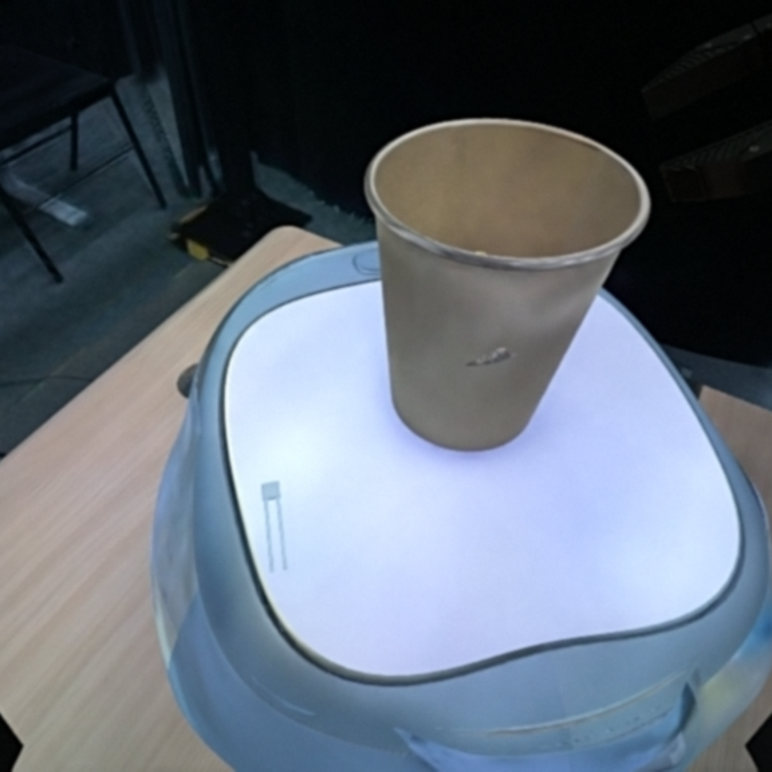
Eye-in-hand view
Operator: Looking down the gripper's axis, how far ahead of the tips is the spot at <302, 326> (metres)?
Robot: 0.141 m.
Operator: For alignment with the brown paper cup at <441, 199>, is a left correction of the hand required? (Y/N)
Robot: N.
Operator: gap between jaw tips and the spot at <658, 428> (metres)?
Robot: 0.144 m.
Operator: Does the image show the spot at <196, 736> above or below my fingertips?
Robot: Below.
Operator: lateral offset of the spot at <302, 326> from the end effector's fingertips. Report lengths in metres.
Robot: Left by 0.026 m.
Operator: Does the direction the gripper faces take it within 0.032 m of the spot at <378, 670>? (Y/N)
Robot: N.
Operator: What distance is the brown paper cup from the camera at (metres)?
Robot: 0.178 m.
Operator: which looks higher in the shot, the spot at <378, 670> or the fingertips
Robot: The fingertips.
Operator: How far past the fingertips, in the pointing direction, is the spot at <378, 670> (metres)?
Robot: 0.020 m.
